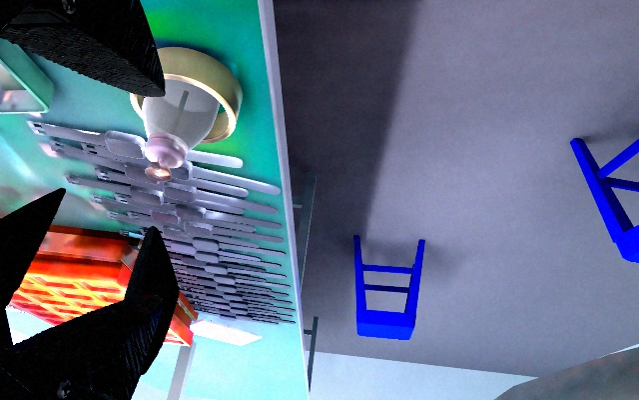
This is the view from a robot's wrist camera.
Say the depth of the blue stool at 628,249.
about 1.27 m
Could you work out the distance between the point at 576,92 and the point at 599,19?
about 0.27 m
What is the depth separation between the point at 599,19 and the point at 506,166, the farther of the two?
about 0.58 m
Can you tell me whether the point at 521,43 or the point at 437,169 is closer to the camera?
the point at 521,43
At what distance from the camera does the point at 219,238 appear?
about 0.74 m
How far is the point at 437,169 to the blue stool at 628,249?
about 0.71 m
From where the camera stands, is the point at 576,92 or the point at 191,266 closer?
the point at 191,266
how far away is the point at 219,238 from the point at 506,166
about 1.34 m
